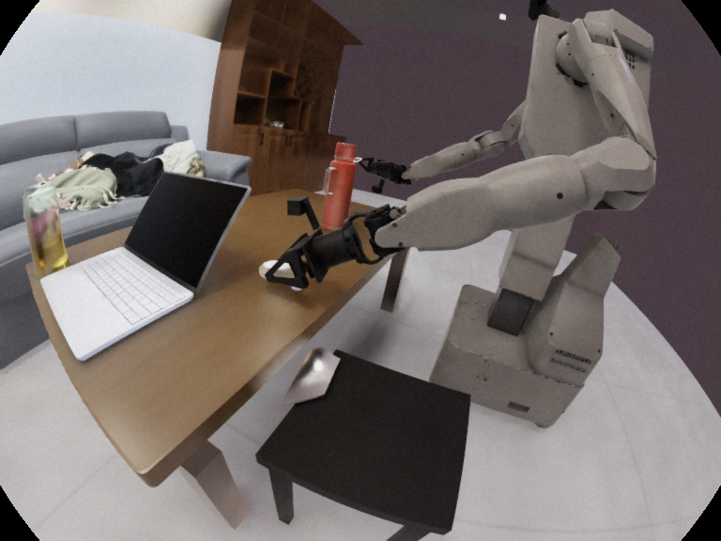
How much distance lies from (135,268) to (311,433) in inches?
18.25

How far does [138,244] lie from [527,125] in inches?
40.76

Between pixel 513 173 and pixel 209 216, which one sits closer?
pixel 513 173

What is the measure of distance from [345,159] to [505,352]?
29.95 inches

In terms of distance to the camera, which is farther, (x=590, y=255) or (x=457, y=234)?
(x=590, y=255)

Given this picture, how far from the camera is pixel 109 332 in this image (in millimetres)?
299

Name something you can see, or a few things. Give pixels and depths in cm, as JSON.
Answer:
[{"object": "red bottle", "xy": [336, 185], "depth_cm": 83.7}, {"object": "low stool", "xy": [334, 440], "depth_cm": 35.0}, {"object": "clear bottle", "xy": [41, 248], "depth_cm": 33.7}, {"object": "silver laptop", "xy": [110, 279], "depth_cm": 40.6}]

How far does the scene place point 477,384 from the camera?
79.2 centimetres

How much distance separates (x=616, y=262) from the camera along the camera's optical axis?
667 millimetres

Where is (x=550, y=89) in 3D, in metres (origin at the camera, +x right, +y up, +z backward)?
(0.532, 0.506, -0.574)

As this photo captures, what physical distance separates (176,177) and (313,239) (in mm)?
396

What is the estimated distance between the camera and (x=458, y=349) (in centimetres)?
78.5

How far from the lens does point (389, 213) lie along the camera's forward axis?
0.425 m

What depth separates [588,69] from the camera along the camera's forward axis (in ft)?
1.227

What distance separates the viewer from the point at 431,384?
47.8 cm

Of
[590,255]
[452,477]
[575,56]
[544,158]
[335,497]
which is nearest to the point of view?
[335,497]

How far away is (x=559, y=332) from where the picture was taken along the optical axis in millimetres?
680

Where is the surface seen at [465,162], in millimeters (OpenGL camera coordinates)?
(444, 460, -1114)
